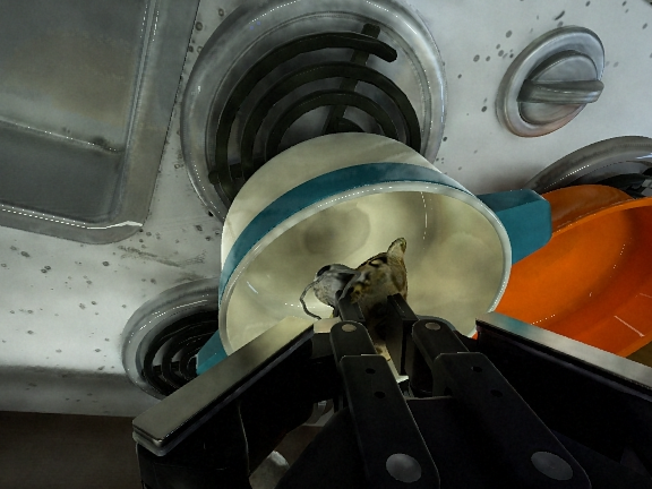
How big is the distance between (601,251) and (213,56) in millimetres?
270

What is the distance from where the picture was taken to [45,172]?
0.625 ft

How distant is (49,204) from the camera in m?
0.18

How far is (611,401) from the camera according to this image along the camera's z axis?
0.319ft

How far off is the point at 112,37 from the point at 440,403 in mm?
232

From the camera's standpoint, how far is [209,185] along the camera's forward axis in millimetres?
178

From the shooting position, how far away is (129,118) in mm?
219

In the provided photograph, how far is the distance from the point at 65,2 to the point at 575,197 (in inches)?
11.28

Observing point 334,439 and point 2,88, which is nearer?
point 334,439

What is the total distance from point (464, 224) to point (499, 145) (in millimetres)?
69

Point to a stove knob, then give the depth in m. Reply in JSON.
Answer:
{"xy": [552, 82], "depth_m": 0.194}

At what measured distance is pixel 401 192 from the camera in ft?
0.65

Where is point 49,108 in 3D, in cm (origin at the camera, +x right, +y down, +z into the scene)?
(-16.3, -8.0, 20.4)

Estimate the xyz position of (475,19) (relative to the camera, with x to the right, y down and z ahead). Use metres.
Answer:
(0.066, -0.101, 0.177)

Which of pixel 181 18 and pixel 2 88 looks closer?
pixel 181 18

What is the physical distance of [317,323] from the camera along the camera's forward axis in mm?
136

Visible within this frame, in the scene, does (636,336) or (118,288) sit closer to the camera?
(118,288)

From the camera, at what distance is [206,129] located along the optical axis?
0.535ft
